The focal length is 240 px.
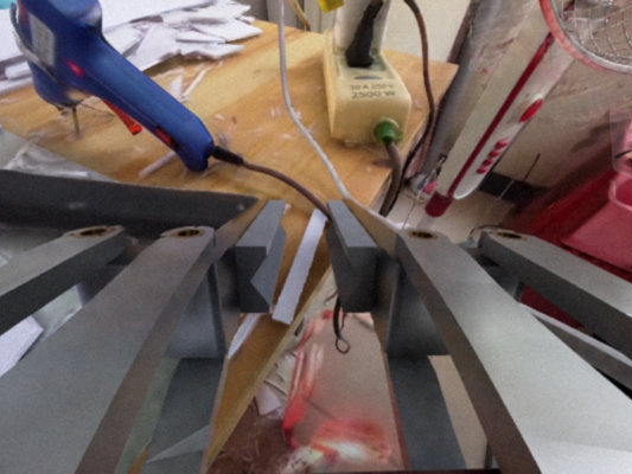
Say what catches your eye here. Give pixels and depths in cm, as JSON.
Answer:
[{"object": "blue hot glue gun", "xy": [61, 53], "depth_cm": 12.3}, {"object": "dark power cable", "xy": [425, 45], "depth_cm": 18.6}, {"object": "small white strip", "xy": [291, 290], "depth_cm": 11.0}, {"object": "electric fan", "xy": [538, 71], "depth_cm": 31.7}, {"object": "beige power strip", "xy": [375, 84], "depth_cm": 16.9}]

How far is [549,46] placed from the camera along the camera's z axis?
0.970 feet

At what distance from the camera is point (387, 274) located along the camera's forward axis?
52 mm

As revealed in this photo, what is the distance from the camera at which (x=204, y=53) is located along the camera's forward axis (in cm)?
26.2

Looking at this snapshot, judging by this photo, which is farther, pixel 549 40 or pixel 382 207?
pixel 549 40

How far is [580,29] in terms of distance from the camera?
0.284 meters

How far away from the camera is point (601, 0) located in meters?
0.269

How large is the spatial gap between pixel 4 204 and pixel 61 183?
0.023 meters

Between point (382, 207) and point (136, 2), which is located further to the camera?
point (136, 2)

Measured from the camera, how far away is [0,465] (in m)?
0.012

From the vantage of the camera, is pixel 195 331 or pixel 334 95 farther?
pixel 334 95

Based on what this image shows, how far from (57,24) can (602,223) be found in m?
0.914

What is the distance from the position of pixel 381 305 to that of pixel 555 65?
0.454 meters

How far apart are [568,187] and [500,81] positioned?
61.8cm

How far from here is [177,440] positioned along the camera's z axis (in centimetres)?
3.7

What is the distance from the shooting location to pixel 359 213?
0.088 metres

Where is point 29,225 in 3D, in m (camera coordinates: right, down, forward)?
(-0.145, -0.006, 0.119)

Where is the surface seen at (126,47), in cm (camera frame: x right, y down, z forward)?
(-19.3, -19.1, 24.2)
